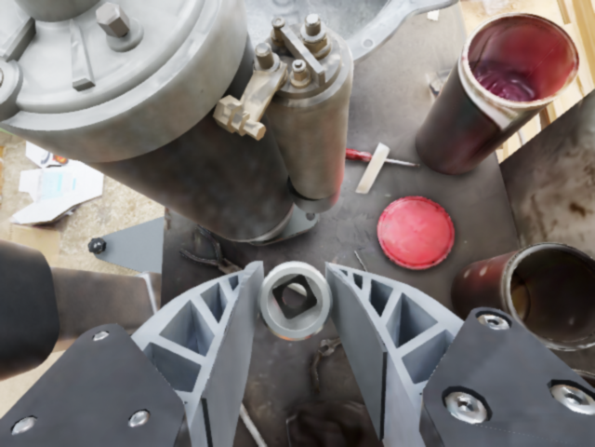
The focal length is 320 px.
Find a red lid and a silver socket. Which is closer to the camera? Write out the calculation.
Red lid: at (422, 223), depth ≈ 47.5 cm
Silver socket: at (268, 297), depth ≈ 10.2 cm
Comparison: 10.2 < 47.5
Closer to the camera: silver socket
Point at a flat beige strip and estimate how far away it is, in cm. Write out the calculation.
Pixel: (376, 163)
Opposite edges: (361, 193), (385, 145)
Size in the image = √((385 - 361)² + (193 - 145)²) = 54 px
Physical size ≈ 8.4 cm
Depth = focal length × physical size / size in the image = 320 × 8.4 / 54 = 49.8 cm
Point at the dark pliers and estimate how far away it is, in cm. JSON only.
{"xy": [221, 263], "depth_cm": 48.9}
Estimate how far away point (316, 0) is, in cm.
49.4
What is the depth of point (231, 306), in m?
0.080
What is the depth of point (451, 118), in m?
0.381
